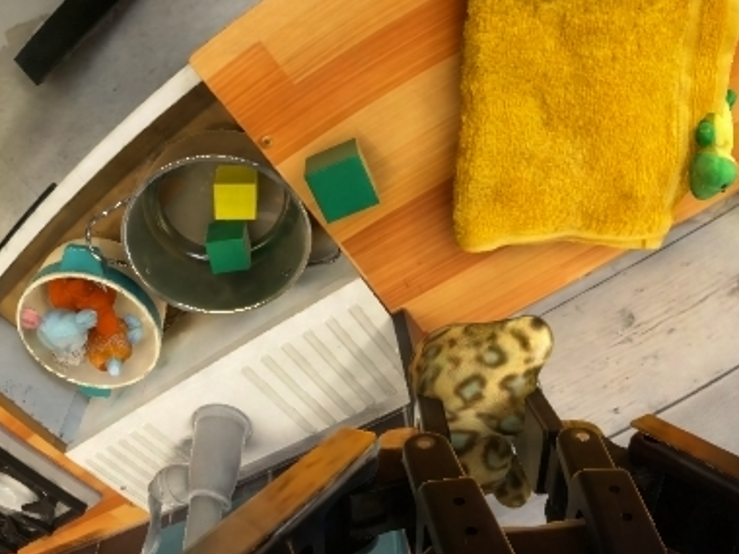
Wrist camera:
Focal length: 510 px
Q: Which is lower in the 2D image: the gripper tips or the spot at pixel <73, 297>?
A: the gripper tips
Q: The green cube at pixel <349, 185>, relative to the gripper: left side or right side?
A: left
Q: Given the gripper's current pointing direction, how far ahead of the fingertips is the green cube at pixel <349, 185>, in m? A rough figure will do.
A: about 0.10 meters
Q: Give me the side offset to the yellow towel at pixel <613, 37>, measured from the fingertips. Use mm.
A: right 86 millimeters
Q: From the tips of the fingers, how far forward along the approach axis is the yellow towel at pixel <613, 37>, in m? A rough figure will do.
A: about 0.09 meters
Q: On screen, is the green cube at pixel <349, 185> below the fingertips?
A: no
